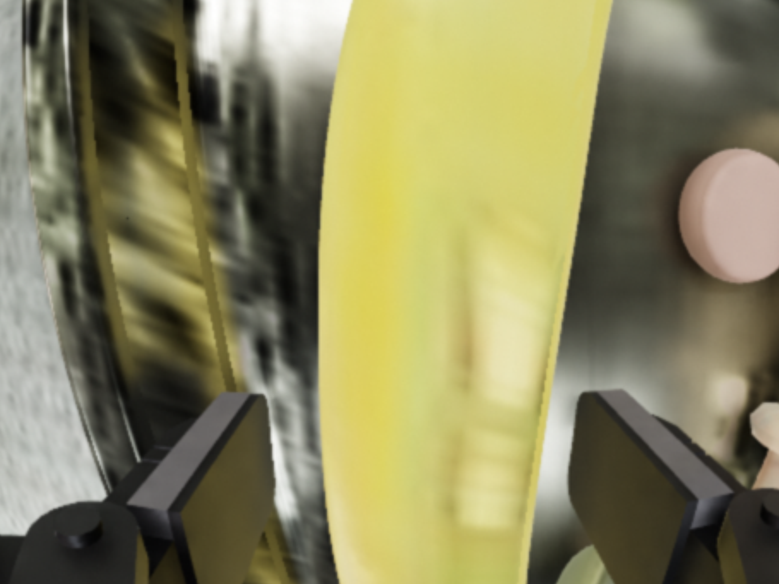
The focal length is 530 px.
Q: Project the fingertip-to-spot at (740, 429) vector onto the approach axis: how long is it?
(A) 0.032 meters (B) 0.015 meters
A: (B)
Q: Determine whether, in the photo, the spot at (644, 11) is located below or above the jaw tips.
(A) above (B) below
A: (A)
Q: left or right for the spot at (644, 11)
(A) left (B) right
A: (B)
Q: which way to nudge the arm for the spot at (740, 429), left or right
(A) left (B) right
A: (B)
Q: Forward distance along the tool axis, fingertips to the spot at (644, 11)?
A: 0.015 meters.
